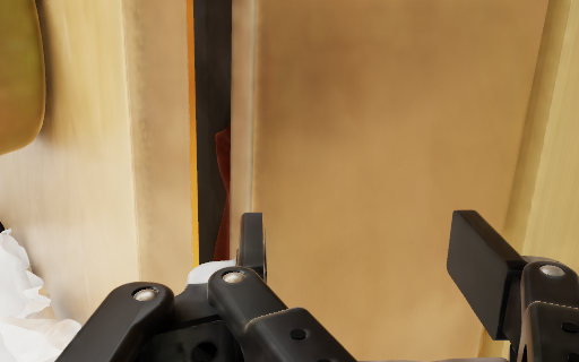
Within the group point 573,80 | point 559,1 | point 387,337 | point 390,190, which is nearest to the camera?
point 390,190

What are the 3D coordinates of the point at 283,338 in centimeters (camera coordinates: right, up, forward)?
(-0.1, -2.7, 9.1)

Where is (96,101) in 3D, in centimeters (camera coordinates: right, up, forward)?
(-6.9, 2.8, 19.2)

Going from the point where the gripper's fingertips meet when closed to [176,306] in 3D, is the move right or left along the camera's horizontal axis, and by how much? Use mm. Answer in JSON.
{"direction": "left", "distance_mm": 45}

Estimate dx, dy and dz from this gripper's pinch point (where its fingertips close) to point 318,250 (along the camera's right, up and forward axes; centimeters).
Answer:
(-0.8, -1.5, 7.7)

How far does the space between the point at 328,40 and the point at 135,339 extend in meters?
0.150

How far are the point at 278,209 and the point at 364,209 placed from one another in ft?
0.178

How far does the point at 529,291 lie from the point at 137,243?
0.126m

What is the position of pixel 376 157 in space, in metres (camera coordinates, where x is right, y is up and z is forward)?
(0.041, 0.011, 0.254)

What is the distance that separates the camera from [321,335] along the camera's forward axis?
3.61 inches

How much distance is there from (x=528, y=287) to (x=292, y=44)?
0.126 meters

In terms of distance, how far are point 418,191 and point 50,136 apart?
185 millimetres

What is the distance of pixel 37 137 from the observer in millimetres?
274

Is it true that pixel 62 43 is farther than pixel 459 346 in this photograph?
No

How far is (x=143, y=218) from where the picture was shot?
18.4cm

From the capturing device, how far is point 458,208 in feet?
1.031

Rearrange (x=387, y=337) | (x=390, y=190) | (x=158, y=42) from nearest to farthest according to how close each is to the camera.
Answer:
1. (x=158, y=42)
2. (x=390, y=190)
3. (x=387, y=337)

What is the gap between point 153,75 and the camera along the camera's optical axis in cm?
17.2

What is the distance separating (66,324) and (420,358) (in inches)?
8.25

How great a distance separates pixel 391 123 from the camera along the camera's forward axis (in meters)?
0.254

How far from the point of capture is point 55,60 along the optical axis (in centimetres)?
22.4

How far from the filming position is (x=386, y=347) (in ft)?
1.014

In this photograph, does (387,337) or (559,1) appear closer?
(387,337)

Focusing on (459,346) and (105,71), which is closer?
(105,71)

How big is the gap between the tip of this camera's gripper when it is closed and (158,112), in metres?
0.075

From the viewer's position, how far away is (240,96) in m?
0.207

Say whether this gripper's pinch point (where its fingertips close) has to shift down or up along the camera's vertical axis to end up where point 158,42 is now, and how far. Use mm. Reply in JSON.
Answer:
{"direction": "up", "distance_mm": 61}
